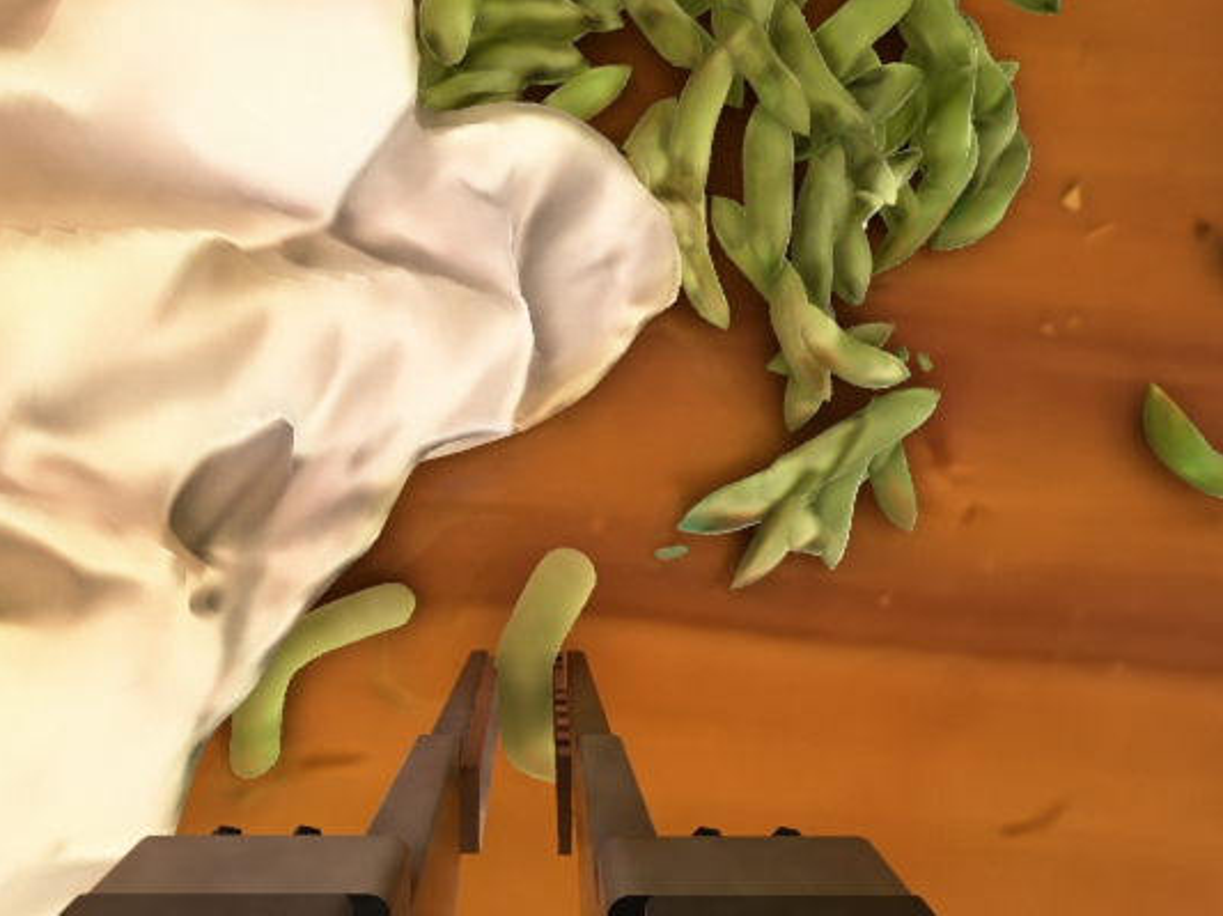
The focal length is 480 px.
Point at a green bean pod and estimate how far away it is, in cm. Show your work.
Location: (519, 666)
Opposite edges: (515, 766), (558, 548)
Size in pixels = sqrt((558 - 515)^2 + (766 - 548)^2) = 222 px
True size ≈ 4.8 cm
Depth = focal length * true size / size in pixels = 480 * 4.8 / 222 = 10.4 cm
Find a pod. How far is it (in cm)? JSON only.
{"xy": [994, 203], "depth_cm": 12.9}
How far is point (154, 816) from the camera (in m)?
0.116
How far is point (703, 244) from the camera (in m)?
0.129
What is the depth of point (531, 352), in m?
0.124
